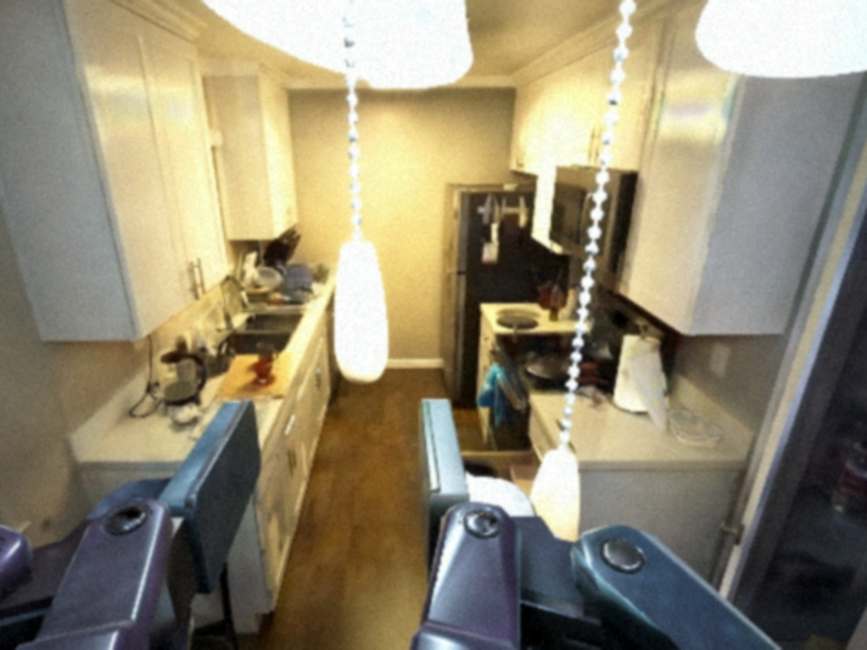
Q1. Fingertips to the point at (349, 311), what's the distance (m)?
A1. 0.033m

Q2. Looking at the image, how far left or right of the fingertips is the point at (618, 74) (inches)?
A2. 2.4in to the right

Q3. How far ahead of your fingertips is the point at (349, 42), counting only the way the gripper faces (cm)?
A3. 2.5cm

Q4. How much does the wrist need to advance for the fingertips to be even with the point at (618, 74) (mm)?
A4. 10mm

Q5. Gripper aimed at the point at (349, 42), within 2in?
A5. no

